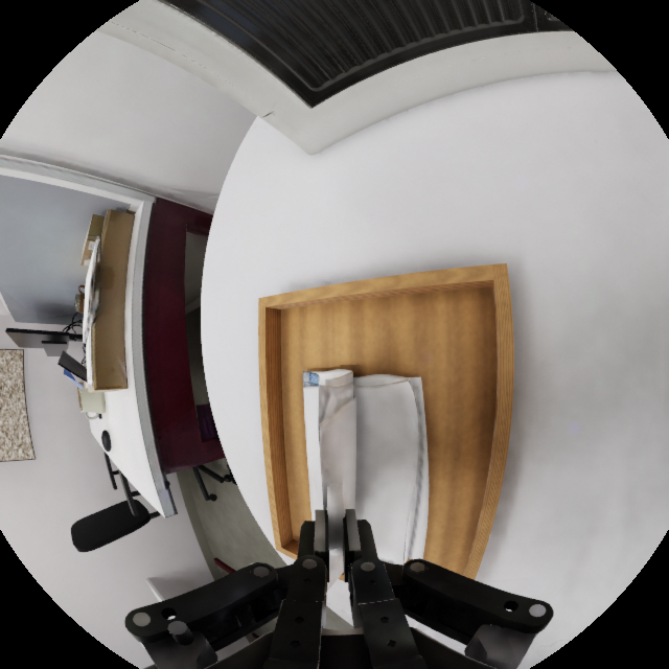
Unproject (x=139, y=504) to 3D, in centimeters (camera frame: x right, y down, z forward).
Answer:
(-122.1, 106.4, 111.1)

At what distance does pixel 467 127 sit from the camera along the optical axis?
136 millimetres

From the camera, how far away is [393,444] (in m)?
0.15

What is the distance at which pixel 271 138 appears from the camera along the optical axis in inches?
9.70

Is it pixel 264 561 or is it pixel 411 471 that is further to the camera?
pixel 264 561

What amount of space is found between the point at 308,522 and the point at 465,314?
13.7cm

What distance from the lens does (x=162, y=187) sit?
21.40 inches

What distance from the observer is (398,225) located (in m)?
0.17

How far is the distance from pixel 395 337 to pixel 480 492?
4.39 inches

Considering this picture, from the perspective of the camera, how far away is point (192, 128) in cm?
39.3

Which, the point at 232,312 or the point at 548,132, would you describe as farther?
the point at 232,312

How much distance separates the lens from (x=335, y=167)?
0.645ft

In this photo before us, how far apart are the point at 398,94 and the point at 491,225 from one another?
12.9 centimetres

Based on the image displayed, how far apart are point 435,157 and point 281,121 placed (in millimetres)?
122

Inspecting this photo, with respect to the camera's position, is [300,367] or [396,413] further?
[300,367]

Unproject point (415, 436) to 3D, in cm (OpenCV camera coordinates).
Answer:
(4.7, 6.0, 14.3)

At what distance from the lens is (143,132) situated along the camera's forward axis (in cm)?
34.8
